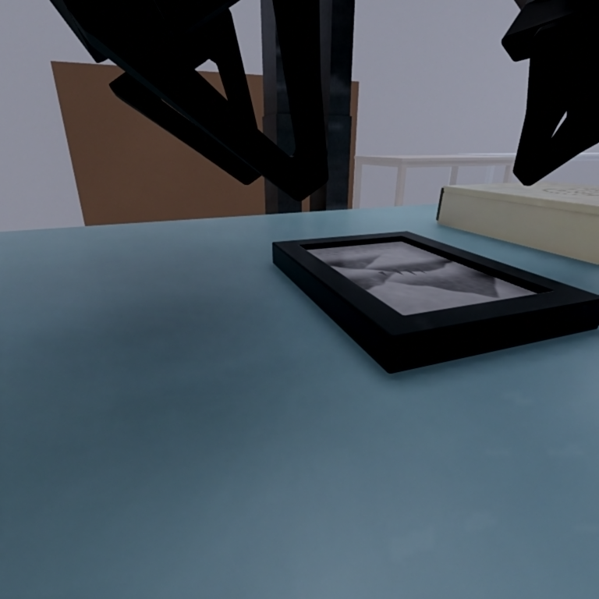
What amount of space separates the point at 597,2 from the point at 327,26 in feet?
1.743

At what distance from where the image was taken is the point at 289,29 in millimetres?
109

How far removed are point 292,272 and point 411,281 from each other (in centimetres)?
7.0

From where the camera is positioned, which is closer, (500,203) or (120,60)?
(120,60)

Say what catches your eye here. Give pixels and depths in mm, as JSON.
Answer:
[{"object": "beige box", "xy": [555, 217], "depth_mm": 289}]

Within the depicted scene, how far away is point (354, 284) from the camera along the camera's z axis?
18.4cm

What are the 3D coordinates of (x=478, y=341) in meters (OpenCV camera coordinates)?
(0.070, 0.016, 0.149)

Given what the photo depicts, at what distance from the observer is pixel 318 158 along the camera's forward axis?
13.3 cm

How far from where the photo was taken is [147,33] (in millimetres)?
92

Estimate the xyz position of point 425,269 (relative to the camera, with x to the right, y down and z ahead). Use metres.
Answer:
(0.073, -0.017, 0.220)

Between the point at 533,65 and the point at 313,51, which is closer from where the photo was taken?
the point at 313,51

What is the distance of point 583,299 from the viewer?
0.166 metres

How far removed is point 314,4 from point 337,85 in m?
0.600

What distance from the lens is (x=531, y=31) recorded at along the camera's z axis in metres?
0.217

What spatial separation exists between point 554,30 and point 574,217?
0.426 ft

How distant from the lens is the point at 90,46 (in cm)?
12.0

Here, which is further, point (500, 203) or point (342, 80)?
point (342, 80)

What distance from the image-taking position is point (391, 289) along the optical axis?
18.9 cm
